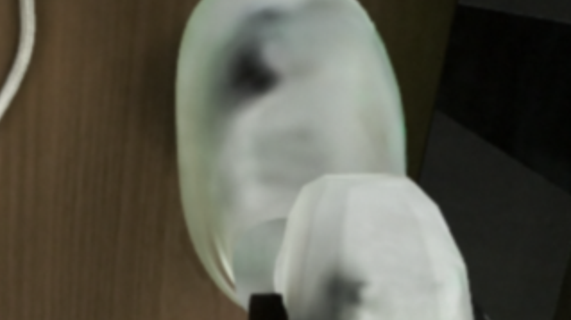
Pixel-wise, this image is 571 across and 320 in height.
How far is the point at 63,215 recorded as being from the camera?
41.0cm

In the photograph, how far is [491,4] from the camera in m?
1.02

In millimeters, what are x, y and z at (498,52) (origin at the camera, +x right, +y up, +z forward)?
(165, 83, 659)

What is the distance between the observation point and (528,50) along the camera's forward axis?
23.74 inches

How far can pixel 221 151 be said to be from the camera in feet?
0.75

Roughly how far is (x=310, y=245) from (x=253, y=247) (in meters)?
0.05

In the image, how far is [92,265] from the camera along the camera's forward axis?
1.370 ft

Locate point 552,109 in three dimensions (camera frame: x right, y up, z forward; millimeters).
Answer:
(172, 32, 550)

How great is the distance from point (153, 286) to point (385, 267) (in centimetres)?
30.0

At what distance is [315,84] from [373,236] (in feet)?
0.32

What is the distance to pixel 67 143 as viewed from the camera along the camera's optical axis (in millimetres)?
402

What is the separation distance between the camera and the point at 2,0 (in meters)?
0.38

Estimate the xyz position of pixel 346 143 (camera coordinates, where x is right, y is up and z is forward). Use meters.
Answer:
(0.016, 0.004, 0.224)

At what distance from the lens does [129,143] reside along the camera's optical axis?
15.94 inches

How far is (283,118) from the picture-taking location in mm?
226
